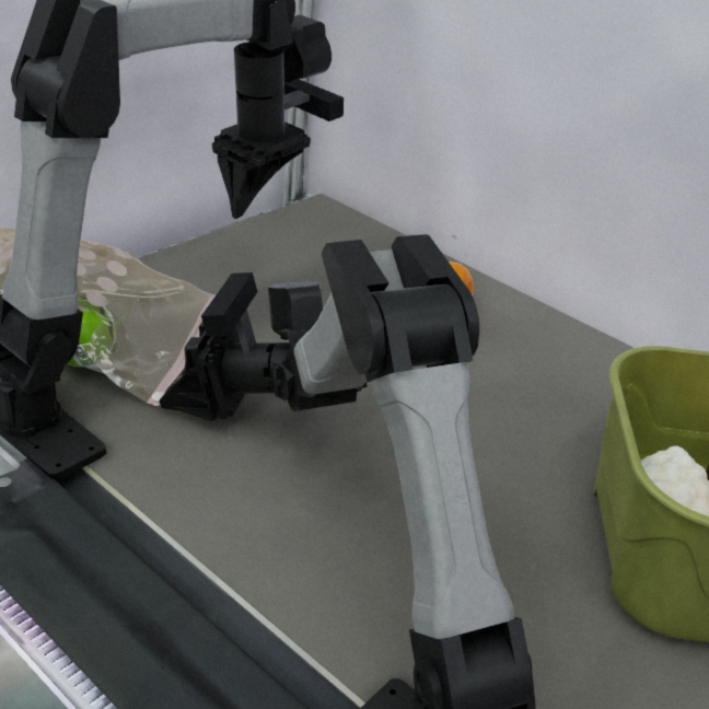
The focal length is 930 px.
Query: Estimate the camera's range to the surface at [245, 200].
[A] 2.378 metres
[B] 0.559 metres
[C] 4.905 metres
[D] 1.153 metres
Result: D
Query: From the camera, how far is the surface at [544, 184]?
[A] 4.007 metres
[B] 6.973 metres
[C] 1.323 metres
[D] 2.302 metres
Result: C
Query: Of the surface at [462, 468] and the surface at [529, 349], which sits deeper in the scene?
[A] the surface at [529, 349]
[B] the surface at [462, 468]
Result: A
Query: When you look at this photo, can you tell me which of the two, the surface at [287, 465] or the surface at [378, 619], is positioned farther away from the camera that took it?
[A] the surface at [378, 619]
[B] the surface at [287, 465]
Result: B
Query: Taking 0.6 metres as the threshold, is the surface at [564, 538] beyond it from the camera?
[A] Yes
[B] No
Result: A
Query: How far is the surface at [544, 184] to the surface at [564, 538]?
[A] 1.789 metres
[B] 3.203 metres
[C] 0.558 metres
[D] 0.999 metres
Result: C
